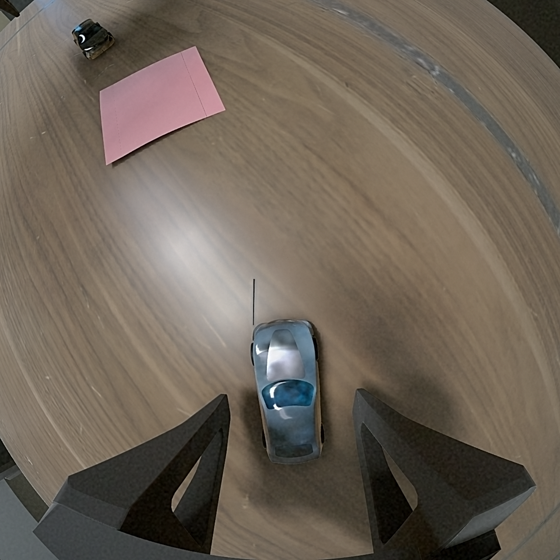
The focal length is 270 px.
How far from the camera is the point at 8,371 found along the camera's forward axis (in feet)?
0.415

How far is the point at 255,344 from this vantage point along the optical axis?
107mm

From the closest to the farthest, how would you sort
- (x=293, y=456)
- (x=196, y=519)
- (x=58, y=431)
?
(x=196, y=519)
(x=293, y=456)
(x=58, y=431)

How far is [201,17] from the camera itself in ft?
0.456

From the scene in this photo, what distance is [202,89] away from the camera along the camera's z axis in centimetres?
13.2

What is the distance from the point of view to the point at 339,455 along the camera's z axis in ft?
0.387

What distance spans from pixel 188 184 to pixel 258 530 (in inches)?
8.05

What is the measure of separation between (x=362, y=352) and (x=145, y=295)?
11.0cm

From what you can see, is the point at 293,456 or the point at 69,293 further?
the point at 69,293

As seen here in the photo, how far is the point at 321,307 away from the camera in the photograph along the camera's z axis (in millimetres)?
123

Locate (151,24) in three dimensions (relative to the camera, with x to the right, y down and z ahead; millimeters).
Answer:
(-110, -219, 141)

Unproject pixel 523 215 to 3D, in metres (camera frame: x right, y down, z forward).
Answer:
(0.156, -0.042, 0.122)

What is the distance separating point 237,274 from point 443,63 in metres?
0.211

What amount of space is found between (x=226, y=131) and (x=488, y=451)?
0.250 m

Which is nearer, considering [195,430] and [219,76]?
[195,430]

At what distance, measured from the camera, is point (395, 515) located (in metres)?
0.062

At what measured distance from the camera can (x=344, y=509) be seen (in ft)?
0.378
